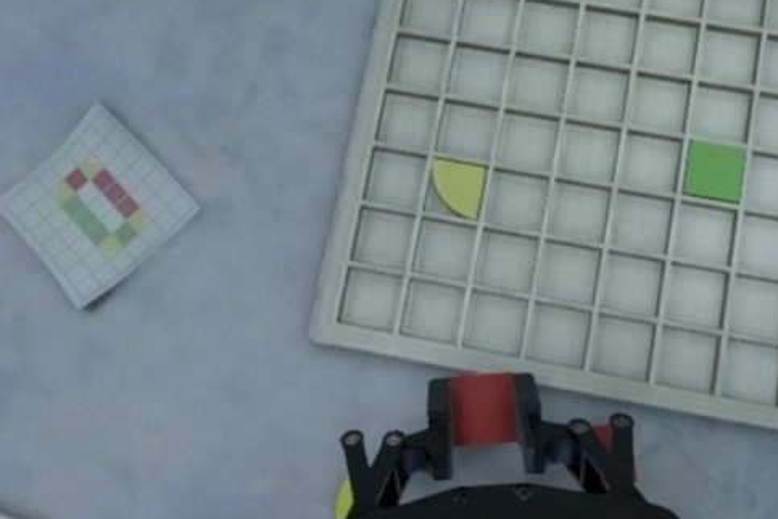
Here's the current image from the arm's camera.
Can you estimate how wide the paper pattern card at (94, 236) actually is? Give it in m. 0.072 meters
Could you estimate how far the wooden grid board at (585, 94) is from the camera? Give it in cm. 22.9 centimeters
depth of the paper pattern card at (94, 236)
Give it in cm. 23.0 centimeters
